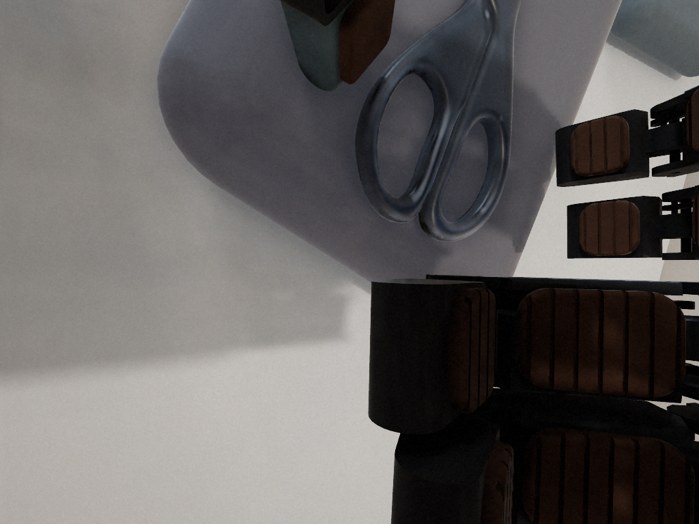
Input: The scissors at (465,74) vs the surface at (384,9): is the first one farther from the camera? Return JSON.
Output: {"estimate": true}
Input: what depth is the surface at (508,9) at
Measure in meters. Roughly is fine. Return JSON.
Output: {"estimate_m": 0.11}
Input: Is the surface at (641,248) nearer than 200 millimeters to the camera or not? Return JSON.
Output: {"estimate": true}
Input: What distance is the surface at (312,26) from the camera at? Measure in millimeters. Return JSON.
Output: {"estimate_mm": 75}
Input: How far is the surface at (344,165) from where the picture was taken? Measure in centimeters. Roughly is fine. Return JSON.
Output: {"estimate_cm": 10}
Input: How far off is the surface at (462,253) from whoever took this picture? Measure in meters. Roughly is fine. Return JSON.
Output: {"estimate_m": 0.13}
